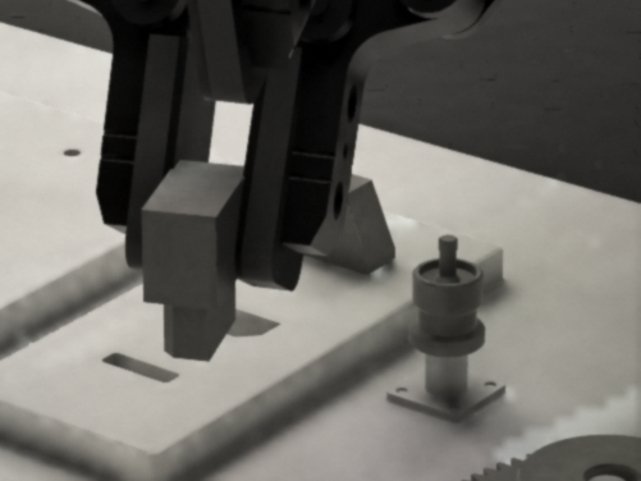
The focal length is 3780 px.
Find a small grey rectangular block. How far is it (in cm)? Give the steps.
Location: (186, 279)
Edge pixels: (182, 357), (195, 161)
Size in the image = sqrt((195 - 182)**2 + (357 - 161)**2) = 196 px
Actual size ~ 3.2 cm
Distance from the camera = focal length * actual size / size in the image = 3780 * 3.2 / 196 = 61.7 cm
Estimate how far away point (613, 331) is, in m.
0.765
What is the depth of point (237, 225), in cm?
60.2
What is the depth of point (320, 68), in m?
0.607
